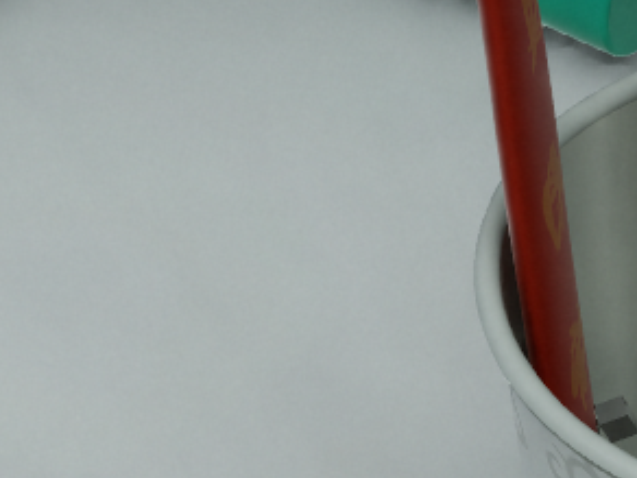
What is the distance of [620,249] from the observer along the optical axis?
1.987 feet

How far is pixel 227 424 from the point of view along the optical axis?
71.2 centimetres

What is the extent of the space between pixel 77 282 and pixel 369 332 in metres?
0.049

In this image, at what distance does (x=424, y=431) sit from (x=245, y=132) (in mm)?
77

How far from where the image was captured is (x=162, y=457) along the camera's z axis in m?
0.707

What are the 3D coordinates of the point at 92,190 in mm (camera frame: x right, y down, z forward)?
(-37, -8, 753)

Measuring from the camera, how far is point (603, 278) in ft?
1.987

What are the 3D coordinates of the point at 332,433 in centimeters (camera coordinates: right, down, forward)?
(0.2, 3.0, 71.0)

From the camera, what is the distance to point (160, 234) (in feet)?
2.445

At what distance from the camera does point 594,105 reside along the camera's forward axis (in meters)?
0.590

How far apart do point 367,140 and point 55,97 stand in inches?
2.12

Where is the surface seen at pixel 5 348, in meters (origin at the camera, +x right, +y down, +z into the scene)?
(-0.050, 0.017, 0.726)

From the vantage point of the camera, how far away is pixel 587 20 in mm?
762

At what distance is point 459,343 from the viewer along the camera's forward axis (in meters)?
0.725

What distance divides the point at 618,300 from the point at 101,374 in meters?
0.134

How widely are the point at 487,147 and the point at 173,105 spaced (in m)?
0.054

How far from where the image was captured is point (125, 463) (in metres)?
0.706
